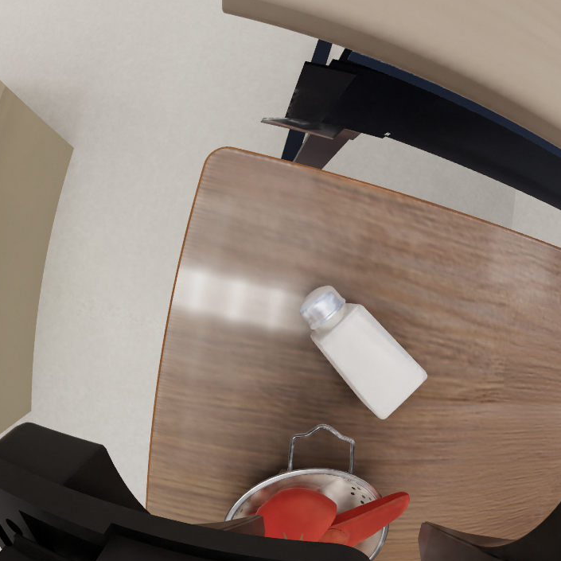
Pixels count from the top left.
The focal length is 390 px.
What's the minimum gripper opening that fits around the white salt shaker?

3.4 centimeters

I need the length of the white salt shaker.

7.8 centimeters

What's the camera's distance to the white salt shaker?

19.8 centimeters

